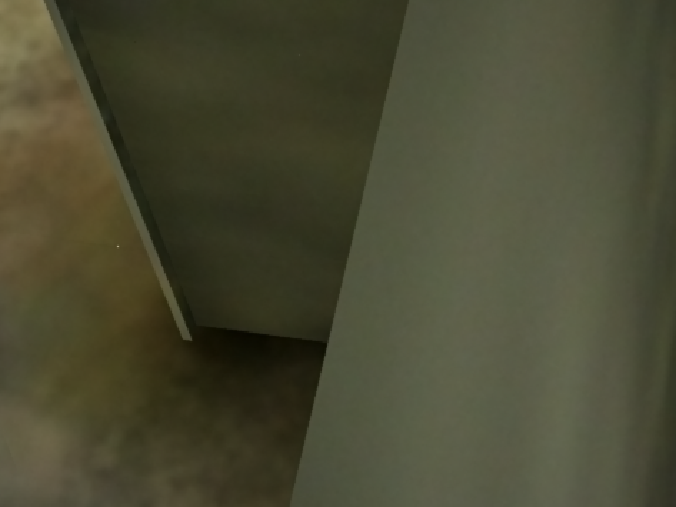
Checking: how far is pixel (3,224) from my camera right now, in metres? Number only. 4.64
What's the range from the camera to pixel (135,410), in metres? Number only. 4.46
I need to know: is pixel (15,92) over 2 m from the camera? yes
From pixel (246,409), how far is pixel (37,249), in metres? Number only. 0.45
